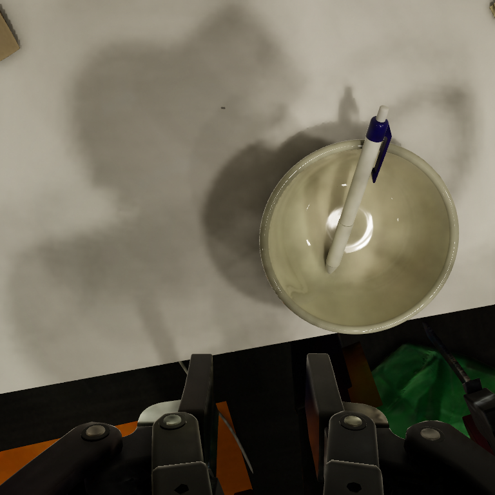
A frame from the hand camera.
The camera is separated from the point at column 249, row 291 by 17 inches.
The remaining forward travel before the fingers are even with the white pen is 7 inches.
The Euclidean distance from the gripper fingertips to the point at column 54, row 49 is 13 inches.
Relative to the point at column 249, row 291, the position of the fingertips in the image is lower.
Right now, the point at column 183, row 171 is 10 inches from the gripper tips.
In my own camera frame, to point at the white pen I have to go up.
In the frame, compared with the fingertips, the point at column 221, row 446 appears lower.
